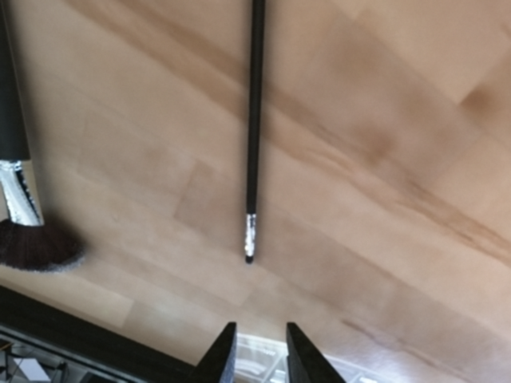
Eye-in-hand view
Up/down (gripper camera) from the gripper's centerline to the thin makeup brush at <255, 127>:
up
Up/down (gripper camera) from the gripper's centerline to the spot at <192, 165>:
up
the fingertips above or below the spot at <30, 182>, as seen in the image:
below
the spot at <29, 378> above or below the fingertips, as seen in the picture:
below
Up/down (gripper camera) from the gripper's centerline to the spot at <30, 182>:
up
